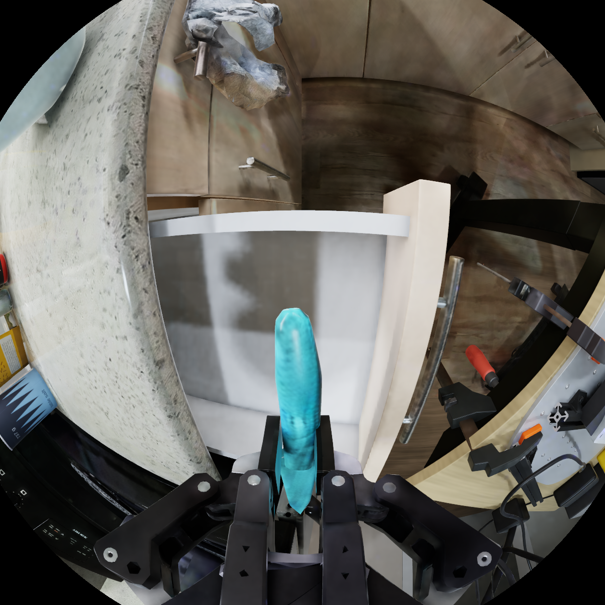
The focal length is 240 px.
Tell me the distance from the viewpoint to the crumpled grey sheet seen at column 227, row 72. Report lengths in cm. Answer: 17.5 cm
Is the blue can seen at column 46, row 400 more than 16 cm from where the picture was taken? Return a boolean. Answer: True
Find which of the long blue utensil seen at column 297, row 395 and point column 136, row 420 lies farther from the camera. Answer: Point column 136, row 420
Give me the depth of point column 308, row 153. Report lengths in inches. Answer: 31.7 in
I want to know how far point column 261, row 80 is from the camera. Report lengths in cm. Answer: 23.1 cm
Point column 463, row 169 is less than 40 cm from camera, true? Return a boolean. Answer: False
